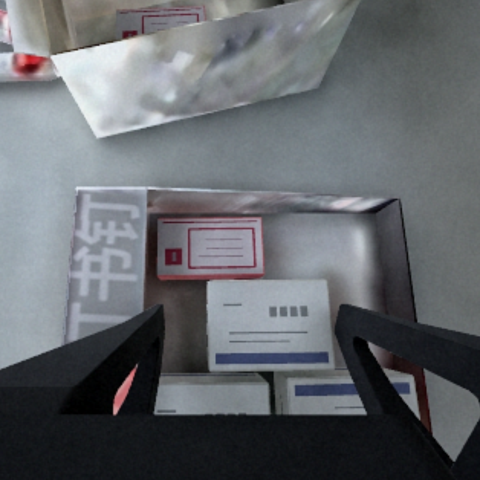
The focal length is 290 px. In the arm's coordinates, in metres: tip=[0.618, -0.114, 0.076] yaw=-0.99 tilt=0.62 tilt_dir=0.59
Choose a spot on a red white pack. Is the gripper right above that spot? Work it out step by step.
Red white pack: pixel (196, 240)
Spot straight below the gripper: (249, 317)
Offset right in the picture: about -0.023 m
Offset up in the picture: about 0.038 m
Picture right, in the arm's axes = (cos(yaw), sin(yaw)) = (cos(-0.99), sin(-0.99)) = (0.549, -0.836)
Picture up, in the arm's axes = (-sin(yaw), cos(yaw)) = (0.836, 0.549)
Move = offset right * picture right + offset up * picture up = -0.023 * (0.549, -0.836) + 0.038 * (0.836, 0.549) = (0.019, 0.040) m
Goal = tip + move = (0.618, -0.114) + (0.019, 0.040) = (0.637, -0.074) m
Length of the move = sqrt(0.019^2 + 0.040^2) = 0.044 m
Lined up (within 0.02 m)? 0.044 >= 0.02, so no
